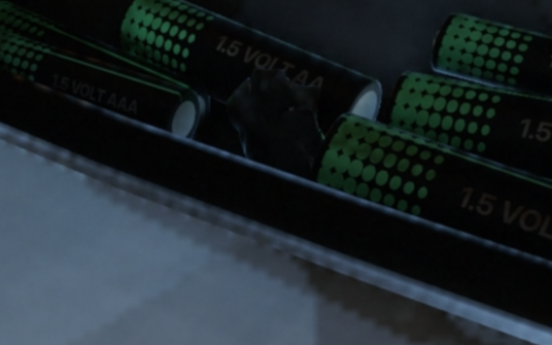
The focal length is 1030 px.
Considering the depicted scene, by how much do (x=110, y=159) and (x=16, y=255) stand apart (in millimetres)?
57

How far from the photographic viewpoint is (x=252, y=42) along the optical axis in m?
0.177

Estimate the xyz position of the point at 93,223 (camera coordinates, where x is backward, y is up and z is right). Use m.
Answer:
(-0.182, -0.009, -0.032)

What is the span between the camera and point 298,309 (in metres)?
0.164

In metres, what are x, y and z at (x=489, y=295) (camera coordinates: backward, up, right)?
(-0.110, -0.013, 0.023)

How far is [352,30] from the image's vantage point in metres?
0.190

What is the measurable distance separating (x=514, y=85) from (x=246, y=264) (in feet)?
0.175

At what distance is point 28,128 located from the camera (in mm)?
138

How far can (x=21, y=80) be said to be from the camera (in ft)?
0.467

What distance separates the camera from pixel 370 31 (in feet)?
0.619

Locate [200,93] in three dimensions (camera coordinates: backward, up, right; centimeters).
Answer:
(-18.1, 1.4, -1.3)

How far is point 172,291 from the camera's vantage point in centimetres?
17.1

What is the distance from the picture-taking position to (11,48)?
0.590 ft

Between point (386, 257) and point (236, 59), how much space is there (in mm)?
70

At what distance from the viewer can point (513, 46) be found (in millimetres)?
167

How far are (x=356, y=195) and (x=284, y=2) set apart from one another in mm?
63
